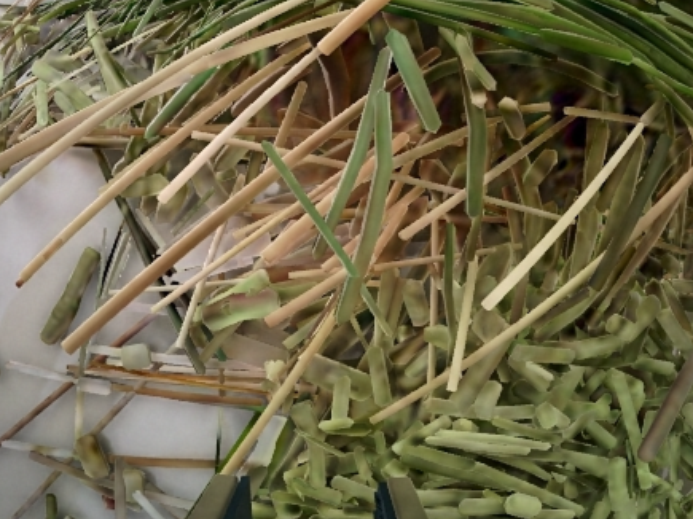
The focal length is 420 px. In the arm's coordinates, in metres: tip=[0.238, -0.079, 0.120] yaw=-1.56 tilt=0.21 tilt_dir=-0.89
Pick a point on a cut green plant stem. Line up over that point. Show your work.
Cut green plant stem: pixel (677, 333)
Spot straight below the gripper: (289, 438)
Offset right in the picture: about 0.149 m
Offset up in the picture: about 0.034 m
Picture right, in the arm's axes = (cos(yaw), sin(yaw)) = (cos(-1.56), sin(-1.56)) = (0.011, -1.000)
Picture up, in the arm's axes = (-sin(yaw), cos(yaw)) = (1.000, 0.011)
Move = offset right * picture right + offset up * picture up = 0.149 * (0.011, -1.000) + 0.034 * (1.000, 0.011) = (0.036, -0.149) m
Goal = tip + move = (0.238, -0.079) + (0.036, -0.149) = (0.274, -0.228) m
Distance to move = sqrt(0.036^2 + (-0.149)^2) = 0.153 m
Lined up already (within 0.02 m)? 0.153 >= 0.02, so no
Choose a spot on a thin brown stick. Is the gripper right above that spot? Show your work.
Thin brown stick: pixel (129, 462)
Spot straight below the gripper: (289, 438)
Offset right in the picture: about -0.069 m
Offset up in the picture: about -0.016 m
Picture right, in the arm's axes = (cos(yaw), sin(yaw)) = (cos(-1.56), sin(-1.56)) = (0.011, -1.000)
Picture up, in the arm's axes = (-sin(yaw), cos(yaw)) = (1.000, 0.011)
Move = offset right * picture right + offset up * picture up = -0.069 * (0.011, -1.000) + (-0.016) * (1.000, 0.011) = (-0.017, 0.069) m
Goal = tip + move = (0.238, -0.079) + (-0.017, 0.069) = (0.221, -0.010) m
Distance to move = sqrt((-0.017)^2 + 0.069^2) = 0.071 m
Lined up (within 0.02 m)? 0.071 >= 0.02, so no
